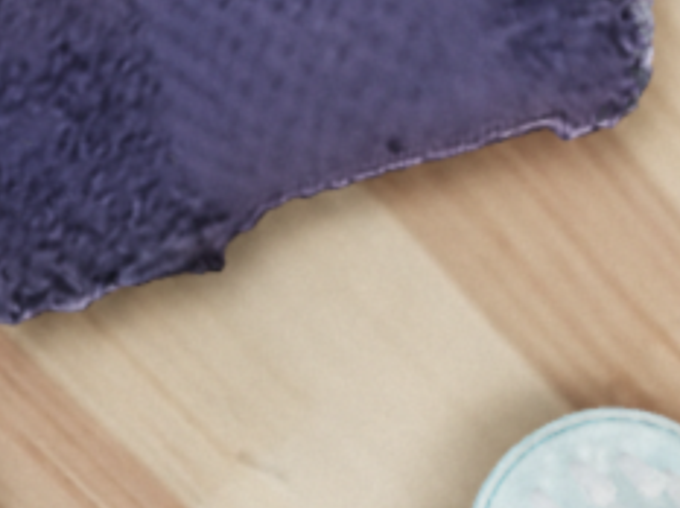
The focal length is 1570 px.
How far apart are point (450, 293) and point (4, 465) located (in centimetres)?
8.1

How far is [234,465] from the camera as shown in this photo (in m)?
0.25

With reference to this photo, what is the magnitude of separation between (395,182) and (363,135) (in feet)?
0.04

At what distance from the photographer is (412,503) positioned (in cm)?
24.9

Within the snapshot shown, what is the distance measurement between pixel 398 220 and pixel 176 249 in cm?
3.3

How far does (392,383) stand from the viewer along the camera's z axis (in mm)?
241

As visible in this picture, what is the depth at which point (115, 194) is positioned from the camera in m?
0.22

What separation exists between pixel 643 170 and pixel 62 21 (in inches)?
3.26

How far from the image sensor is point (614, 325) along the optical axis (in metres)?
0.23

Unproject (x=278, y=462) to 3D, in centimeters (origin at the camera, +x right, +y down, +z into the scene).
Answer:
(-1.0, 3.3, 25.0)

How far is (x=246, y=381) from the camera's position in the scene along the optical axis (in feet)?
0.80

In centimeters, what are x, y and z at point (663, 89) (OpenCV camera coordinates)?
(4.3, -2.2, 21.8)

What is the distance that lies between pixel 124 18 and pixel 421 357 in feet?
0.22

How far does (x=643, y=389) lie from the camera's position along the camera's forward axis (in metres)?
0.24

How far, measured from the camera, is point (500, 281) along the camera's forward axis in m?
0.23

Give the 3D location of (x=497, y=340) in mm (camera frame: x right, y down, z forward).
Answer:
(23, 13, 236)

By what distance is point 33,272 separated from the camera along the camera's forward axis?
0.23m

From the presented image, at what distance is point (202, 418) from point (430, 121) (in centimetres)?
6.5
